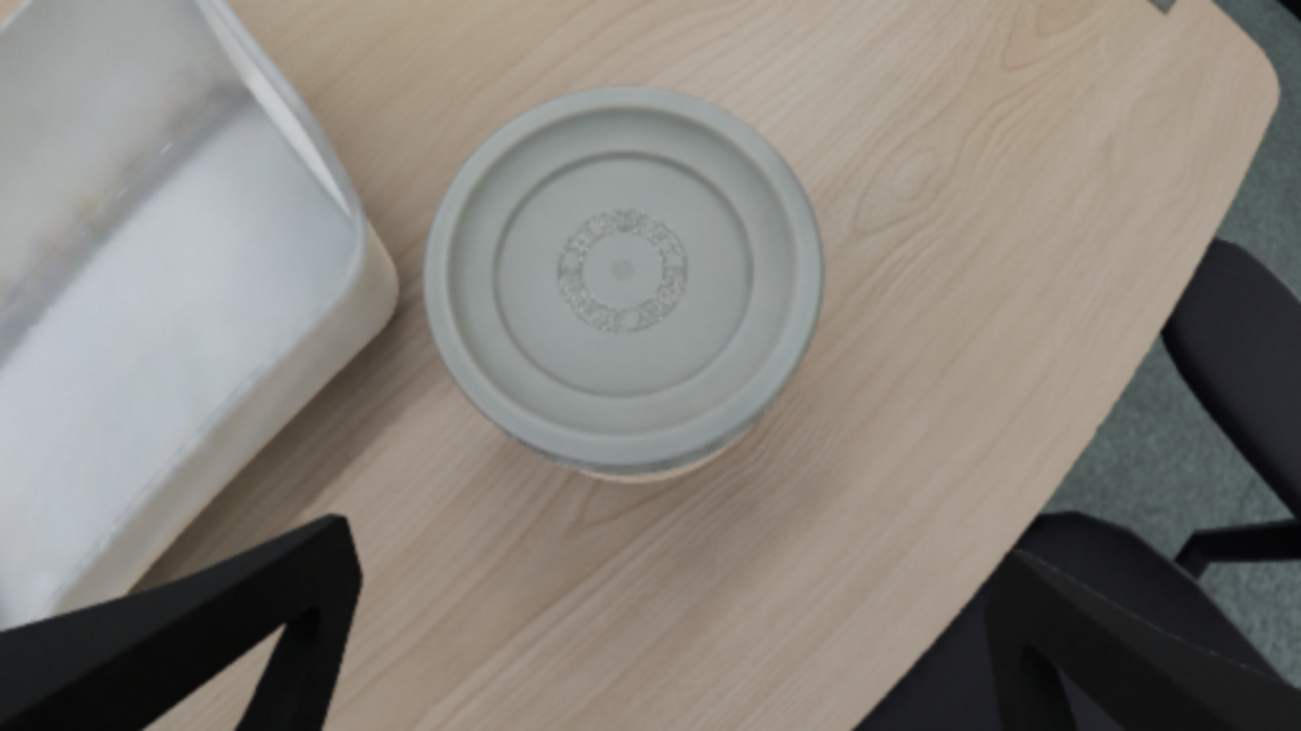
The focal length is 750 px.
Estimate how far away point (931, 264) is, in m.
0.239
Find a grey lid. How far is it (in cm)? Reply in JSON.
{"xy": [663, 313], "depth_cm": 14.7}
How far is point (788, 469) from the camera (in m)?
0.214
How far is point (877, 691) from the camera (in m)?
0.192
